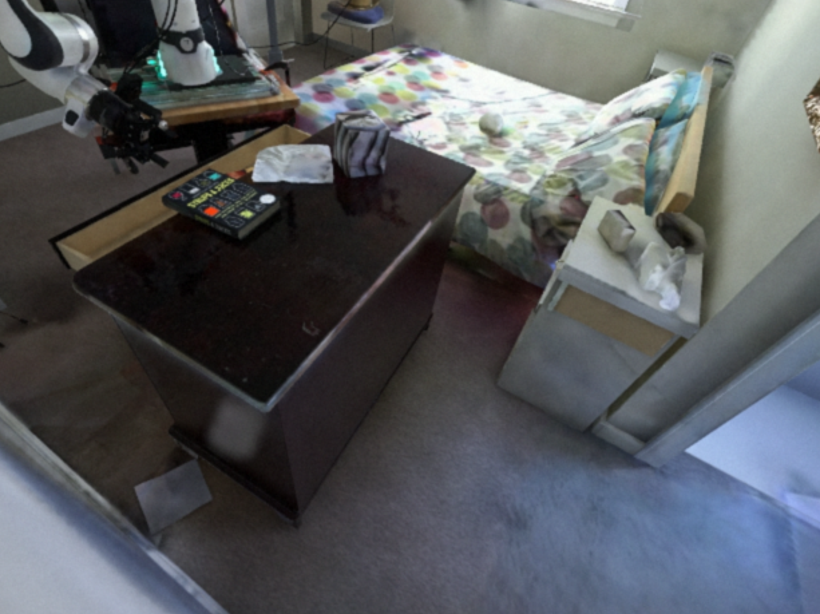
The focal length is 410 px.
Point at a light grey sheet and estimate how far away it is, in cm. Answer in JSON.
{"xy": [161, 506], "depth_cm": 121.5}
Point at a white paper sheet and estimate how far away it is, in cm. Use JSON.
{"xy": [296, 167], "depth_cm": 113.2}
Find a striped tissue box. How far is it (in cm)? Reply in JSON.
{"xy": [365, 131], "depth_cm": 105.1}
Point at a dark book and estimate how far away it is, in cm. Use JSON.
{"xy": [240, 208], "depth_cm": 94.0}
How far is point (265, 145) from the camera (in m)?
1.356
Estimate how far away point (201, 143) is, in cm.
132.6
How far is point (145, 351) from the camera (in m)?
0.908
